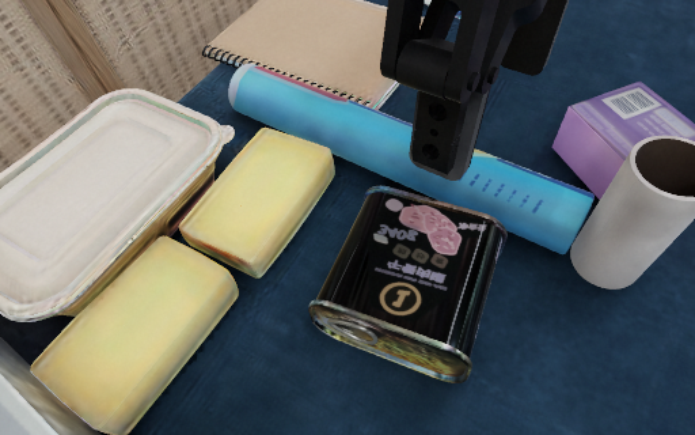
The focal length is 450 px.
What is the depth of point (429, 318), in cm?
24.5
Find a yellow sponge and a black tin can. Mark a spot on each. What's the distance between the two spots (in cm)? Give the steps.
Yellow sponge: at (242, 229), depth ≈ 30.7 cm
Black tin can: at (436, 297), depth ≈ 25.3 cm
Difference across the image ≈ 12.6 cm
Depth difference = 30.7 − 25.3 = 5.4 cm
Total distance = √(difference across the image² + depth difference²) = √(12.6² + 5.4²) = 13.7 cm
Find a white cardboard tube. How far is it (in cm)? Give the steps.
Pixel: (667, 182)
Edges: (598, 286), (690, 140)
Span in pixels = √((690 − 598)² + (286 − 140)²) = 173 px
True span ≈ 10.3 cm
Distance from the camera = focal length × true span / span in pixels = 450 × 10.3 / 173 = 26.8 cm
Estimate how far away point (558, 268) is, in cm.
31.2
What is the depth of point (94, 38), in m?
0.72
